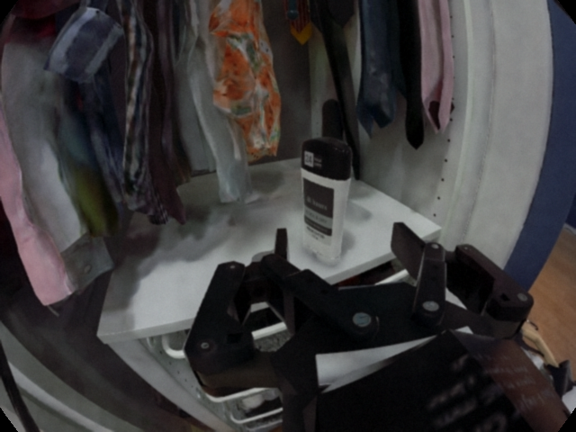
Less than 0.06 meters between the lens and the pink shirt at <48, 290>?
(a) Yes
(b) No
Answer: (b) No
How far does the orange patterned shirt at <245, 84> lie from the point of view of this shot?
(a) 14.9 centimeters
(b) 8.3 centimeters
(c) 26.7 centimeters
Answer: (c) 26.7 centimeters
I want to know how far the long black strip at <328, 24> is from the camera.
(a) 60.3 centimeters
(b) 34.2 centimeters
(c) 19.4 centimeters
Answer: (b) 34.2 centimeters
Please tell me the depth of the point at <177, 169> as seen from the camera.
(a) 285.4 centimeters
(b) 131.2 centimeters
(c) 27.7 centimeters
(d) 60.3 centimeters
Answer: (c) 27.7 centimeters
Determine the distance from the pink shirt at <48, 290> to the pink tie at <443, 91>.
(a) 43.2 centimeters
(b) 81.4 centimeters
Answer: (a) 43.2 centimeters
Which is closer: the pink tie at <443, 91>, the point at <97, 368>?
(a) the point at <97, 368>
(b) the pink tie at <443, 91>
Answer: (b) the pink tie at <443, 91>
